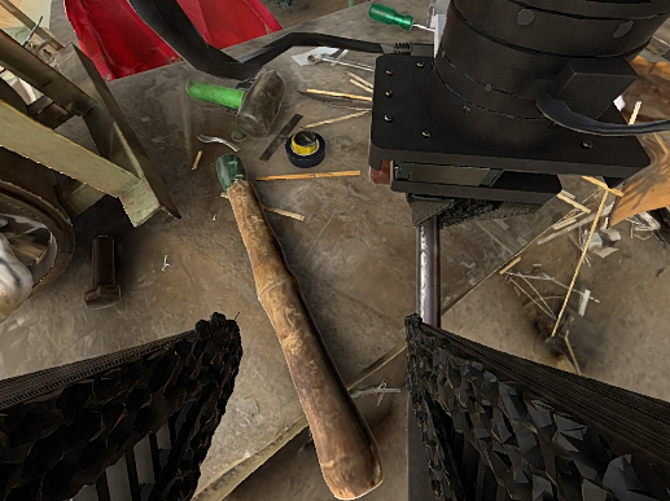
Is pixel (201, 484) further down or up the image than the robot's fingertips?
down

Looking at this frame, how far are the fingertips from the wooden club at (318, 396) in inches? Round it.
6

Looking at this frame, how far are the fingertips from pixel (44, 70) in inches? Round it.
16

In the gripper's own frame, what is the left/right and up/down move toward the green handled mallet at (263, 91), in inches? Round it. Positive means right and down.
[-4, -7]

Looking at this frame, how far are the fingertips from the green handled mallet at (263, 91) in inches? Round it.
15

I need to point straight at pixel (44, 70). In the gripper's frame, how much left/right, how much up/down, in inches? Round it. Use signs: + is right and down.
[-12, -6]

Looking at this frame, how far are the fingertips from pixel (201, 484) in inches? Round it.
10

